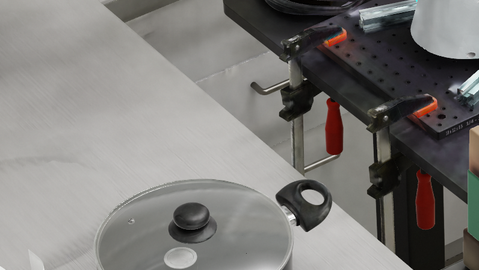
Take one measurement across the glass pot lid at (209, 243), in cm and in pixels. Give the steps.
Actual size ≈ 24.6 cm
Edge pixels: (93, 243), (293, 243)
Size in the image = 293 - 93 = 200 px
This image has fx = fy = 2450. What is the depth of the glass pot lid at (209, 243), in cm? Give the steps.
Depth = focal length × actual size / size in the image = 2450 × 24.6 / 200 = 301.4 cm
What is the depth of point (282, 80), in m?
3.958
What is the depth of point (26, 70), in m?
3.510
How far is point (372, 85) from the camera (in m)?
3.253
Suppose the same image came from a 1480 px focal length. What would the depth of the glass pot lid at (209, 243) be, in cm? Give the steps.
Depth = focal length × actual size / size in the image = 1480 × 24.6 / 200 = 182.0 cm
